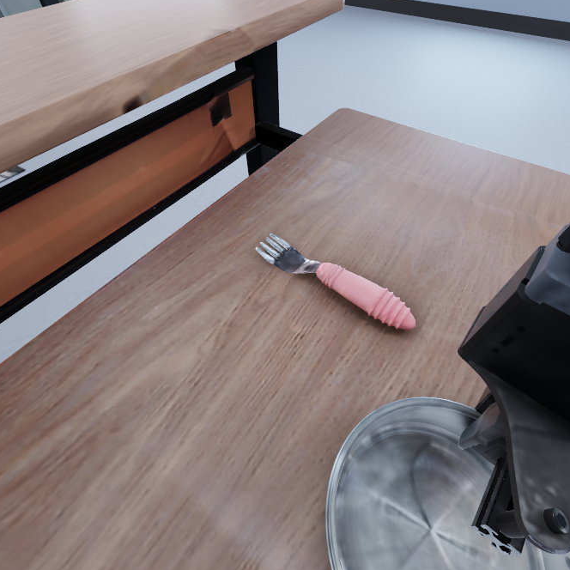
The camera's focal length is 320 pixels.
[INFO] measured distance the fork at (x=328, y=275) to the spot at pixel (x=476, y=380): 11.6 centimetres
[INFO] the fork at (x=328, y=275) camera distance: 23.6 centimetres
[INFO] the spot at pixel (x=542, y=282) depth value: 8.2 centimetres
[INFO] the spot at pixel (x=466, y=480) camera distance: 15.8 centimetres
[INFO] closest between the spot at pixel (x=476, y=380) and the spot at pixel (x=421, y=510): The spot at pixel (x=421, y=510)
